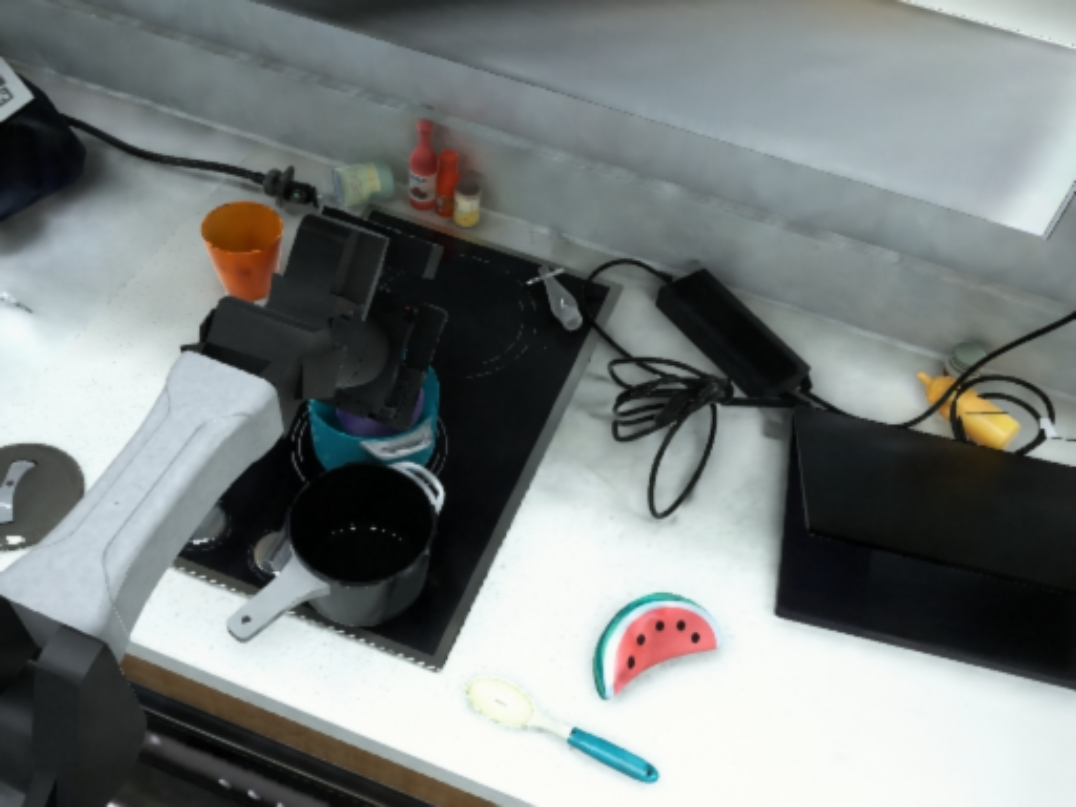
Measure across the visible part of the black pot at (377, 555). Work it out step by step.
Physical size ≈ 12.1 cm
Edge pixels: (284, 528), (415, 600)
Apparent size = √((415 − 284)² + (600 − 528)²) = 149 px
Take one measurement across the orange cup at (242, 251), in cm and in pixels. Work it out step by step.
Physical size ≈ 6.8 cm
Edge pixels: (208, 251), (281, 251)
Apparent size = 281 − 208 = 73 px
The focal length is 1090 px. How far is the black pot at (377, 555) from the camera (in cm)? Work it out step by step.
Distance from the camera = focal length × physical size / apparent size = 1090 × 12.1 / 149 = 88.5 cm
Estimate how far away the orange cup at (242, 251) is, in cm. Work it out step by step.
Distance from the camera = focal length × physical size / apparent size = 1090 × 6.8 / 73 = 101.5 cm
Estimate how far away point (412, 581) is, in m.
0.854
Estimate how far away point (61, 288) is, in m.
1.097
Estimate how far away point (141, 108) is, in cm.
130.1
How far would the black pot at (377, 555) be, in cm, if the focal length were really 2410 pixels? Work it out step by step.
Distance from the camera = focal length × physical size / apparent size = 2410 × 12.1 / 149 = 195.7 cm
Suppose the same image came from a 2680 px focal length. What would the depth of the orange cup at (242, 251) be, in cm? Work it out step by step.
Distance from the camera = focal length × physical size / apparent size = 2680 × 6.8 / 73 = 249.6 cm
